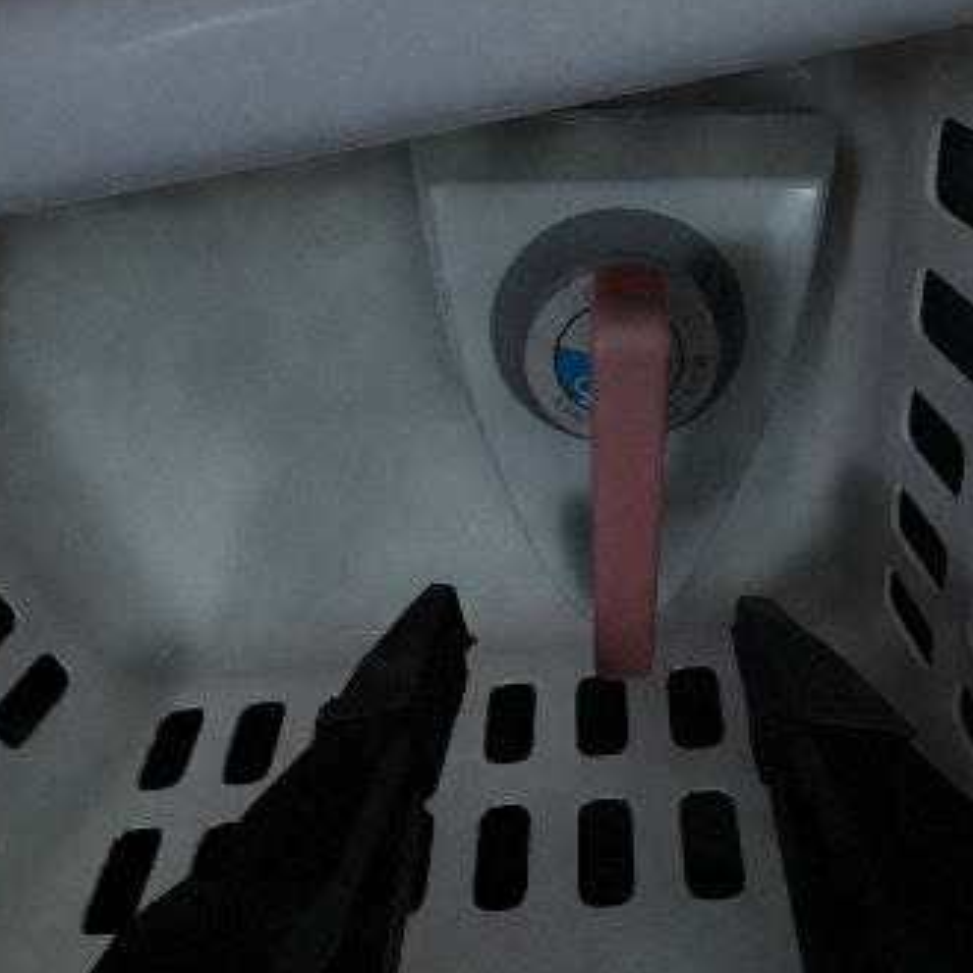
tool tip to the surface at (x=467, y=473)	7.2 centimetres
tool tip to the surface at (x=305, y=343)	9.4 centimetres
